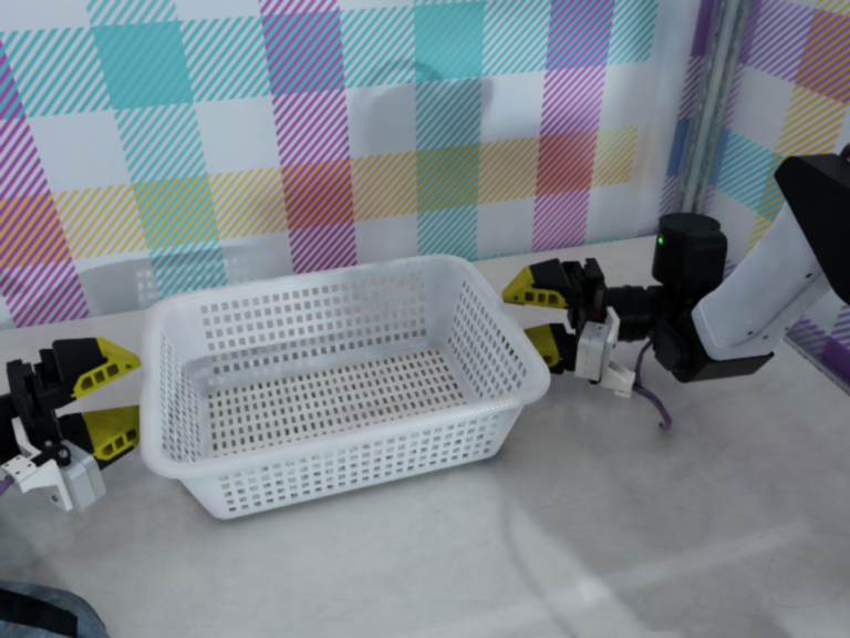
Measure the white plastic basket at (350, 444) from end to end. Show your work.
True size ~ 35.3 cm
Endpoints: (139, 415), (537, 353)
Size in the image = sqrt((537 - 139)**2 + (415 - 353)**2) = 403 px
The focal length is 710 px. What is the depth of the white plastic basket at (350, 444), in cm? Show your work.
Distance = focal length * true size / size in the image = 710 * 35.3 / 403 = 62.2 cm
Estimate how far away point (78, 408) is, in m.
0.754
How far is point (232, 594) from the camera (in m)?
0.570
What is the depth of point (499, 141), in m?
0.947
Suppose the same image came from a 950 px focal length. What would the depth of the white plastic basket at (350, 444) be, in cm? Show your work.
Distance = focal length * true size / size in the image = 950 * 35.3 / 403 = 83.2 cm
